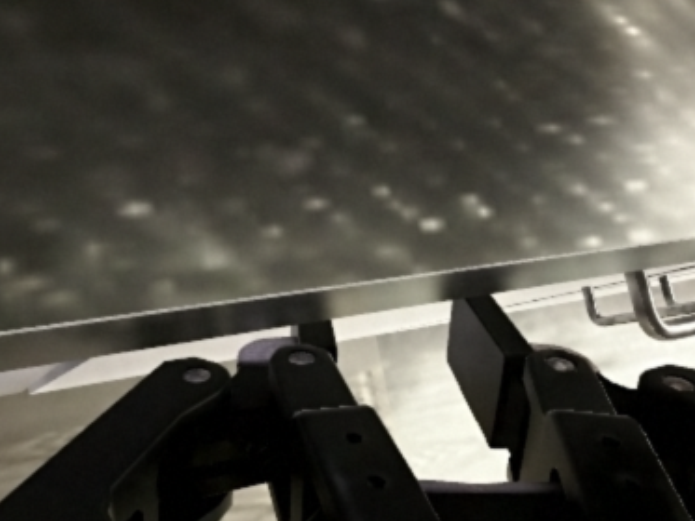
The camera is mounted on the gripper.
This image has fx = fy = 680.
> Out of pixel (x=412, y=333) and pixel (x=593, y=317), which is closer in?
pixel (x=593, y=317)
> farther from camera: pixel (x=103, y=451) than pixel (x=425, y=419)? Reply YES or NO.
NO
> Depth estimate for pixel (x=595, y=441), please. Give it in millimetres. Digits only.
99
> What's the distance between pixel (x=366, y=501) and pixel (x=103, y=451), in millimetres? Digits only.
38
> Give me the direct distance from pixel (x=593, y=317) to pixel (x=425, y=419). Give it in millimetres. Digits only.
565
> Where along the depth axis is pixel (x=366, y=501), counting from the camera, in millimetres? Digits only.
83
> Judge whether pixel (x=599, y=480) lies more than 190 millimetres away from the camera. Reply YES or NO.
NO
